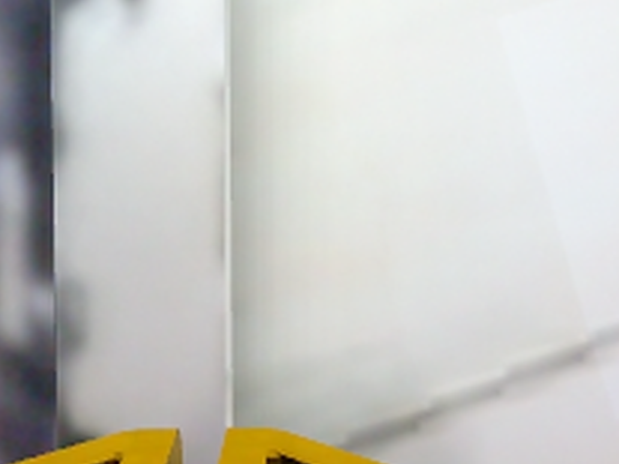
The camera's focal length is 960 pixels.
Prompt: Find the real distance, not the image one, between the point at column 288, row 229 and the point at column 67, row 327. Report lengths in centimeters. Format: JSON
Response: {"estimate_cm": 4.3}

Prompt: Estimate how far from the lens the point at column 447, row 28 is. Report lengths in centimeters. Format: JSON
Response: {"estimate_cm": 16.9}

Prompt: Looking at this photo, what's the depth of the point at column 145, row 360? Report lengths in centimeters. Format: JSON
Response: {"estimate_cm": 14.8}

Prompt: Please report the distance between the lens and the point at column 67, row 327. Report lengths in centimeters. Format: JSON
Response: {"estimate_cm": 14.7}

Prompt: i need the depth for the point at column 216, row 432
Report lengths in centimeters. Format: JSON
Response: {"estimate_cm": 14.9}

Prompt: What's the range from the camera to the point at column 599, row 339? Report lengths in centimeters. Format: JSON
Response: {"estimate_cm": 17.3}

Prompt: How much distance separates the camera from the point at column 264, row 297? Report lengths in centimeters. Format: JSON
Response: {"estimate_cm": 17.0}

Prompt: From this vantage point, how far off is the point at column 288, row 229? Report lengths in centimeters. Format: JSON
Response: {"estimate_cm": 17.0}

